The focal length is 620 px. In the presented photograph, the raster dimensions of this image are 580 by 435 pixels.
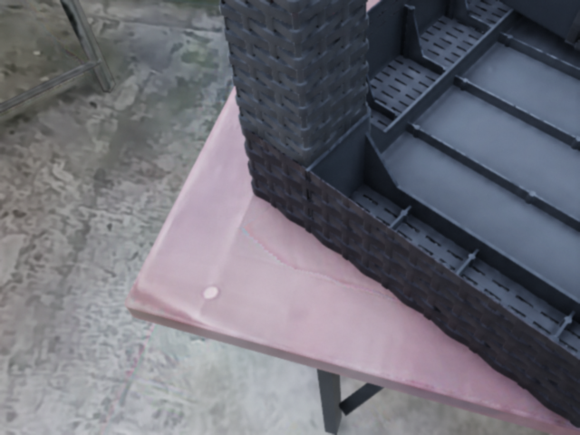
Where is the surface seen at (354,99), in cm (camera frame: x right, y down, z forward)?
(4.1, -7.5, 39.3)

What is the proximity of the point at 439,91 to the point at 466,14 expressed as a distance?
0.313ft

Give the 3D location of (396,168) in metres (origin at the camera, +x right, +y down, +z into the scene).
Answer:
(0.083, -0.038, 0.480)

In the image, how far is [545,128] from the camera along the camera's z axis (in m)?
0.485

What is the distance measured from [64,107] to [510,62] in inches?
52.10

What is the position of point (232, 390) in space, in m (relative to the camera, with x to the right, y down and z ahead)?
(-0.108, 0.323, 1.154)

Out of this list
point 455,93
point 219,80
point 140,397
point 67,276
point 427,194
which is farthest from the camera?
point 219,80

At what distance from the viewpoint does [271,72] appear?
1.149 feet

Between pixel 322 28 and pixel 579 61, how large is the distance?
313mm

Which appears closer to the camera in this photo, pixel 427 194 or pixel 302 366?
pixel 427 194

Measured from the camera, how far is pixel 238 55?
36.1 cm

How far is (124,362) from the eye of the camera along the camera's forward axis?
47.31 inches

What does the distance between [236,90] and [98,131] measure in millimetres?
1238

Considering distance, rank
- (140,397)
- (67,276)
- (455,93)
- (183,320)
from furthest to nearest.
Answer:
(67,276) → (140,397) → (455,93) → (183,320)

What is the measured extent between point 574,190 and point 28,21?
1.759 meters

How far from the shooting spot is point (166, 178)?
4.753 ft

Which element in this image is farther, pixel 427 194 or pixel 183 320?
pixel 427 194

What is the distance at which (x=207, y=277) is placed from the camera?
44.3 cm

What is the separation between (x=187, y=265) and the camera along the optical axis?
1.478ft

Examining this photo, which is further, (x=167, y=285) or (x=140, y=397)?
(x=140, y=397)

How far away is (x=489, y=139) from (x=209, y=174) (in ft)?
0.737

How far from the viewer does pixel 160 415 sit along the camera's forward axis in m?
1.138

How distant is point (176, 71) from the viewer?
1.643 meters
